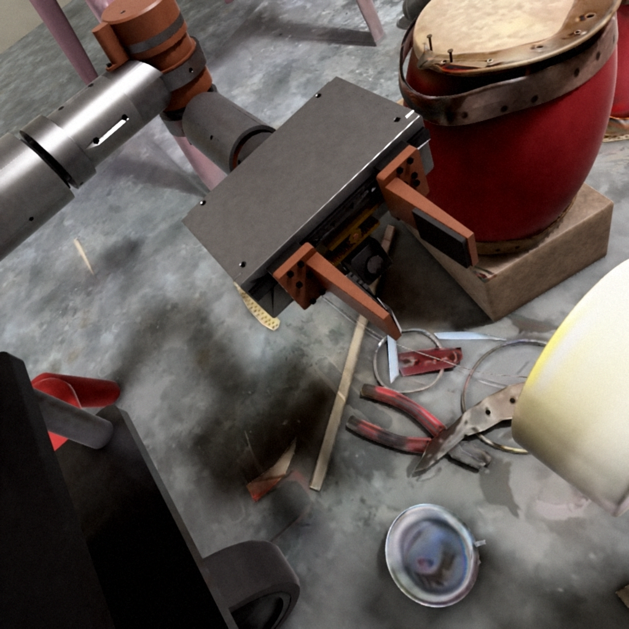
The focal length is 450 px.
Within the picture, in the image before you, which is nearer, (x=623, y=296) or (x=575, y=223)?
(x=623, y=296)

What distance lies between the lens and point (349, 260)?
293 millimetres

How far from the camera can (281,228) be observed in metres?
0.26

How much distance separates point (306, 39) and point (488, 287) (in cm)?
92.0

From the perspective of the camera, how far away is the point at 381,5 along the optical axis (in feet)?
3.52

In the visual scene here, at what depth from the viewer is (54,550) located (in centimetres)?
18.0

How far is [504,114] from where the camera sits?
345mm

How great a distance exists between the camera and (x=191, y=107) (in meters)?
0.36

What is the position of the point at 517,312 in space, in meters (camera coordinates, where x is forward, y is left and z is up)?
(0.565, -0.254, 0.003)

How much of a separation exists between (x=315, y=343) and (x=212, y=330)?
18.4cm

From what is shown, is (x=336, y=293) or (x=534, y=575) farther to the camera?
(x=534, y=575)

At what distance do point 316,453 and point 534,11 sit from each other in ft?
1.59

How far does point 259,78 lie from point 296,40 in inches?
5.73

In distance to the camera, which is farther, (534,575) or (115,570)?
(534,575)

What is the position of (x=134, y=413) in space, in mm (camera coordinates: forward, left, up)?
(695, 278, -152)

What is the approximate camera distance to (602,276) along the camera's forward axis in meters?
0.55

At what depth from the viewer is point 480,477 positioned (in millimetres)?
484
